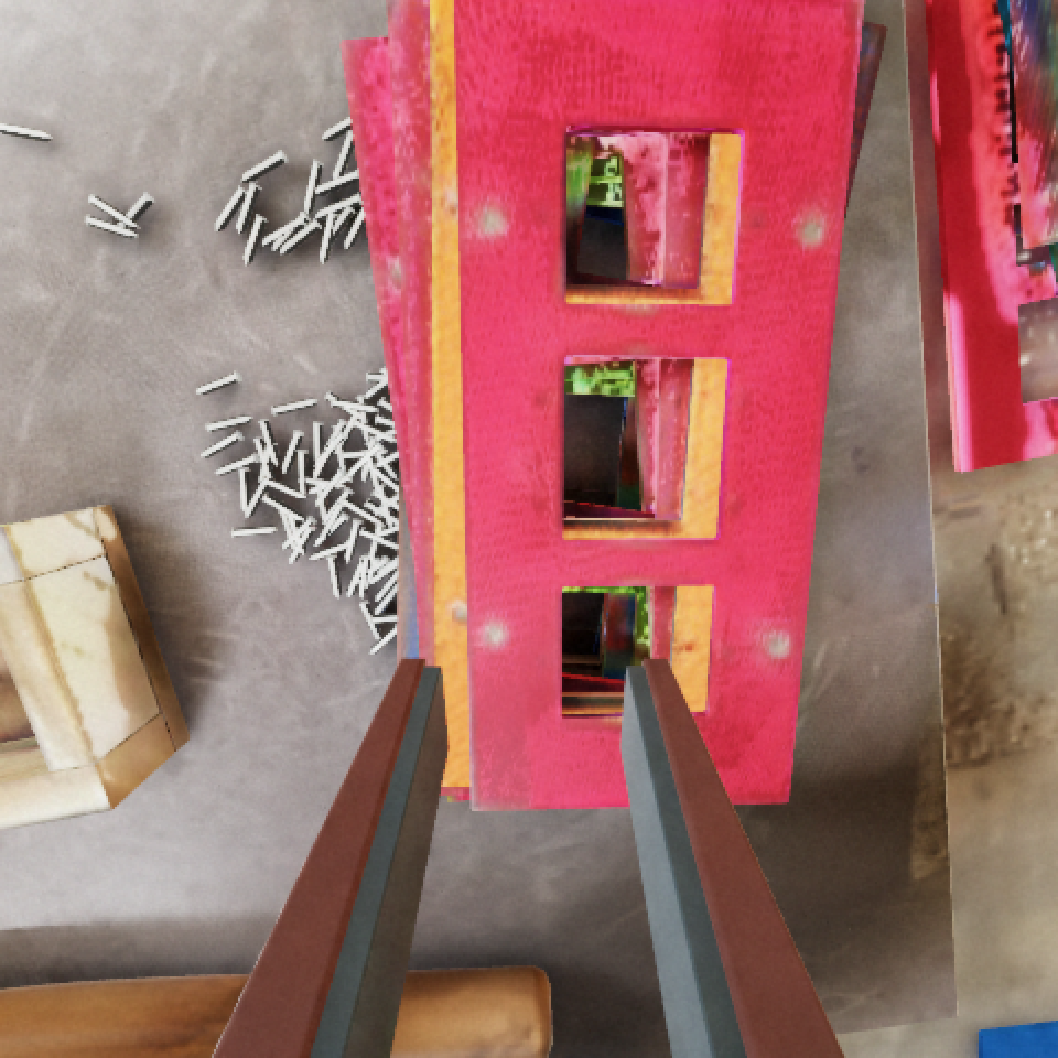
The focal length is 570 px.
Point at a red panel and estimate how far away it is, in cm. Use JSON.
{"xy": [411, 184], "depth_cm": 12.1}
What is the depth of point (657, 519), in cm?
13.6
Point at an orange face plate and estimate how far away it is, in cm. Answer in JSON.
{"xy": [444, 501], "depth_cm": 13.1}
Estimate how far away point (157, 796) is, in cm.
19.8
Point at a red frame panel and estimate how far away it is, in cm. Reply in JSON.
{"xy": [752, 78], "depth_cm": 11.5}
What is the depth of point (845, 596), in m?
0.19
